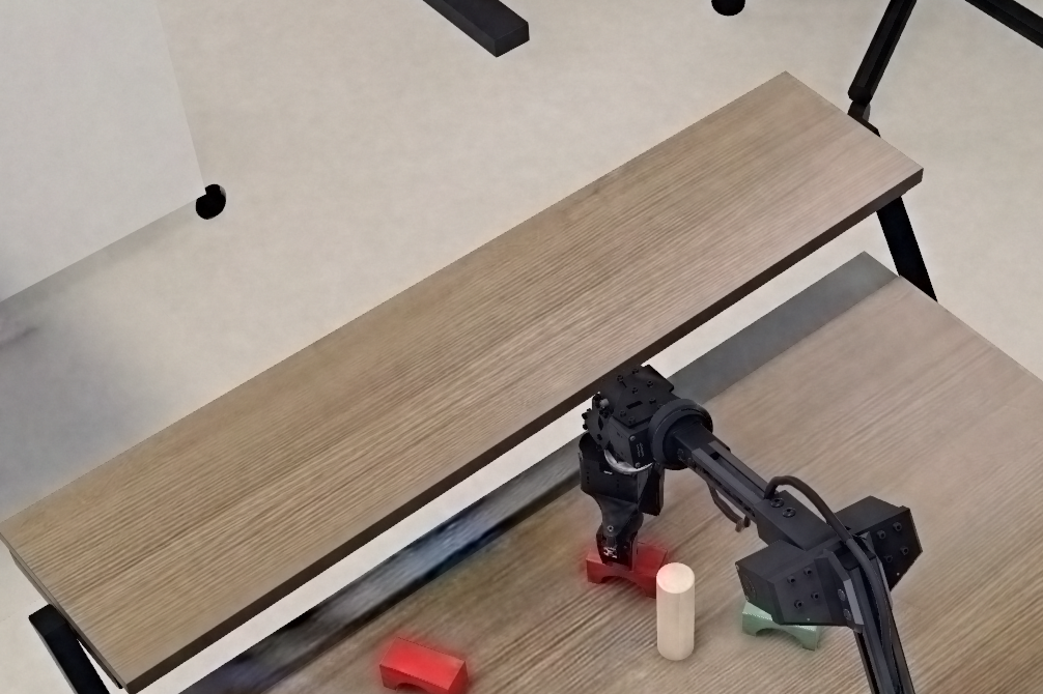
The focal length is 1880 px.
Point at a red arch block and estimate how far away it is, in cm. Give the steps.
Position in the image: (440, 682)
Endpoints: (382, 658), (465, 688)
Apparent span = √((465 − 382)² + (688 − 658)²) = 88 px
True span ≈ 6.8 cm
Distance from the camera = focal length × true span ÷ apparent span = 1880 × 6.8 ÷ 88 = 145.3 cm
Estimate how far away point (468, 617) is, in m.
1.503
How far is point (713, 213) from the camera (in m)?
1.588
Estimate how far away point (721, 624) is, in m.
1.498
